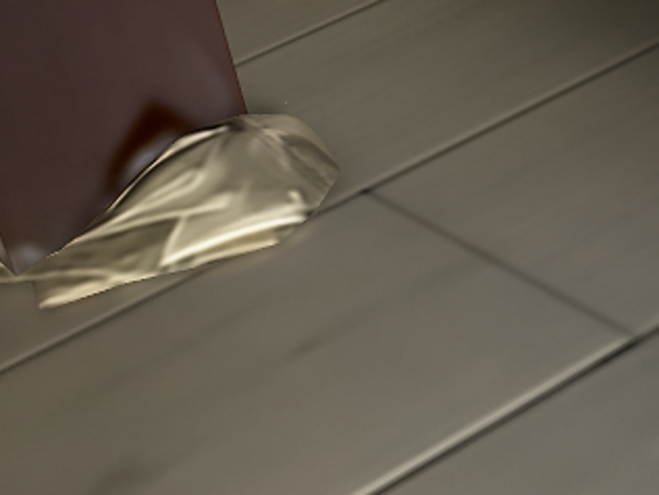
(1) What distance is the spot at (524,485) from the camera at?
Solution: 0.467 metres
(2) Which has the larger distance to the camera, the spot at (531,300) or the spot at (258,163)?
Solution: The spot at (258,163)
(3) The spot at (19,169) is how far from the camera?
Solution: 0.628 metres
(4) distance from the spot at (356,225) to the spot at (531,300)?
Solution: 0.092 metres
